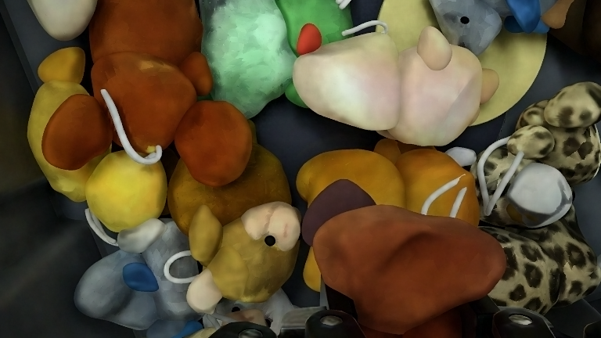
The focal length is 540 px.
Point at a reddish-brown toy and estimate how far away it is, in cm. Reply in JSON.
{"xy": [139, 109], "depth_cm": 18.5}
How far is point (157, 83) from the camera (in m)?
0.19
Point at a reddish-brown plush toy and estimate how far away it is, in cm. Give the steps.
Position in the image: (406, 256)
Edges: (303, 239), (475, 300)
Span in pixels = √((475 − 303)² + (300 − 239)²) = 182 px
True span ≈ 4.7 cm
Depth = focal length × true span ÷ span in pixels = 540 × 4.7 ÷ 182 = 13.9 cm
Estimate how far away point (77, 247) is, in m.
0.22
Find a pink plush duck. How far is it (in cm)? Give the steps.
Position in the image: (445, 91)
Edges: (296, 44), (479, 105)
Span in pixels = √((479 − 296)² + (105 − 44)²) = 193 px
True span ≈ 7.2 cm
Depth = focal length × true span ÷ span in pixels = 540 × 7.2 ÷ 193 = 20.1 cm
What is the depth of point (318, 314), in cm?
12.5
